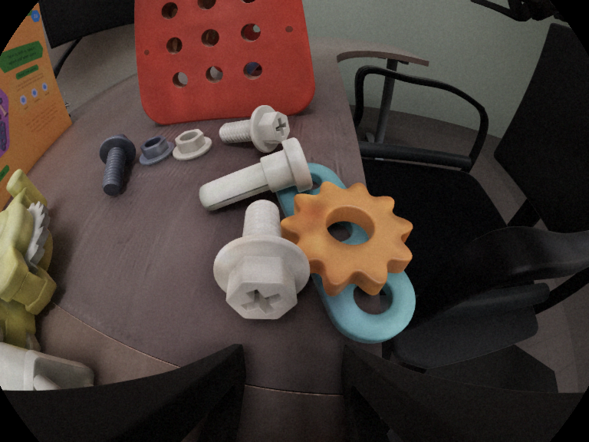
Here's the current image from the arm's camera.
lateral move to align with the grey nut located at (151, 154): left by 11.1 cm
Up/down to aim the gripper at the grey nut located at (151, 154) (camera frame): up
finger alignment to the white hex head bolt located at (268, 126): left by 1.5 cm; up by 9.9 cm
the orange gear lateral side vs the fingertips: right
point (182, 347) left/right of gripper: left
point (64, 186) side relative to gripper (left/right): left
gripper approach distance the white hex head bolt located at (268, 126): 7.5 cm
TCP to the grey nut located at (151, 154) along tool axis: 9.2 cm
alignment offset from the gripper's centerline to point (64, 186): left by 22.9 cm; up by 7.4 cm
